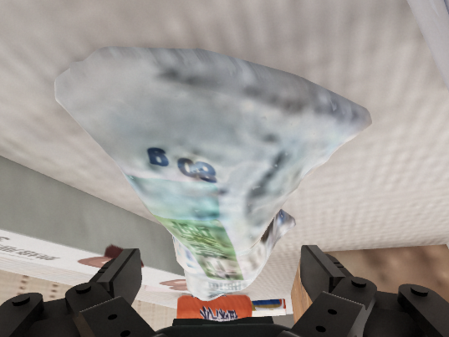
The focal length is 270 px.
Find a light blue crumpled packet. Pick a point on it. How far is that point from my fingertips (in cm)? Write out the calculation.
Where the fingertips would meet: pixel (220, 260), depth ≈ 15.2 cm
Light blue crumpled packet: pixel (222, 194), depth ≈ 11.9 cm
Forward = object depth − fingertip depth = 11.9 − 15.2 = -3.3 cm
Right of the fingertips ≈ 0.1 cm
Down from the fingertips ≈ -3.6 cm
Distance = √(forward² + right² + down²) = √((-3.3)² + 0.1² + (-3.6)²) = 4.9 cm
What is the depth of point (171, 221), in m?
0.139
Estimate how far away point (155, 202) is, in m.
0.129
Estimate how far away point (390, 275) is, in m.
0.282
